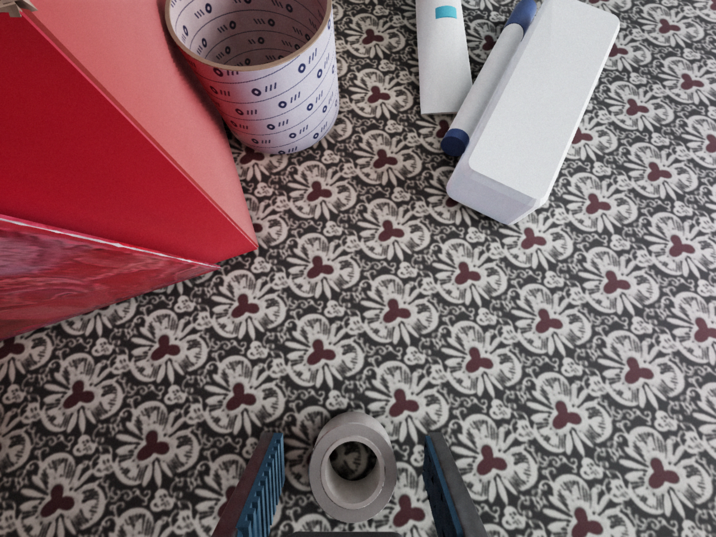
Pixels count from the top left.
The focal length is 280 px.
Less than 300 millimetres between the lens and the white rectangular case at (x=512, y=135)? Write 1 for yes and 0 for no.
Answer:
1
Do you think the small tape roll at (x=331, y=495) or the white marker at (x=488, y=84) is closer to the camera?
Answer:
small tape roll
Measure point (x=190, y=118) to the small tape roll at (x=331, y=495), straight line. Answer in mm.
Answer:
175
